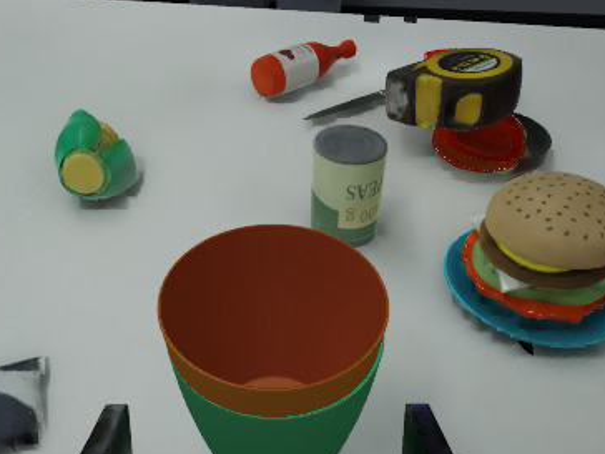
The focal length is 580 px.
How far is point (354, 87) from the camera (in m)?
0.53
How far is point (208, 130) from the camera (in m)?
0.47
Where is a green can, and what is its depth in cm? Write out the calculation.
Location: (351, 180)
Edges: (310, 184), (381, 187)
Size in the image = √((381 − 310)² + (187 − 184)²) = 71 px
True size ≈ 4.2 cm
Distance = focal length × true size / size in the image = 580 × 4.2 / 71 = 34.3 cm
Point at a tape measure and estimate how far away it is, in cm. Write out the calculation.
Location: (484, 87)
Edges: (386, 89), (519, 89)
Size in the image = 519 − 386 = 133 px
True size ≈ 9.1 cm
Distance = focal length × true size / size in the image = 580 × 9.1 / 133 = 39.7 cm
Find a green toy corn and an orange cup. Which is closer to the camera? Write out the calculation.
Green toy corn: pixel (110, 157), depth ≈ 38.4 cm
Orange cup: pixel (300, 338), depth ≈ 25.5 cm
Depths: 25.5 < 38.4
Answer: orange cup
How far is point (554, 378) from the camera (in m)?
0.29
